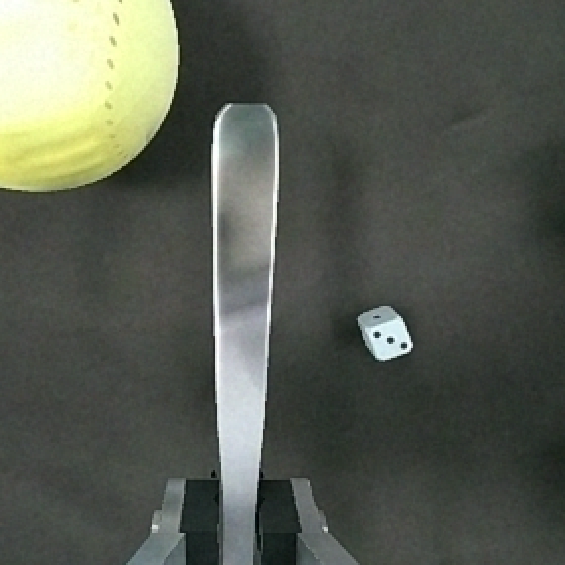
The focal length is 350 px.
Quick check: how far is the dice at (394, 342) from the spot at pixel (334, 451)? 69 millimetres
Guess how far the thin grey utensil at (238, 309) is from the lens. 92 millimetres
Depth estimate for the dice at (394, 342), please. 167 millimetres
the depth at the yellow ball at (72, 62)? 64 millimetres
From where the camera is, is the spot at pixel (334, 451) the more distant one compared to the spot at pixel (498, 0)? yes
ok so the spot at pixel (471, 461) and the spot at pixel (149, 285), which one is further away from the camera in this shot the spot at pixel (471, 461)
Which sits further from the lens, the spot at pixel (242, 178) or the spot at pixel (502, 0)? the spot at pixel (502, 0)
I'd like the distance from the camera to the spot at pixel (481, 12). 144 millimetres
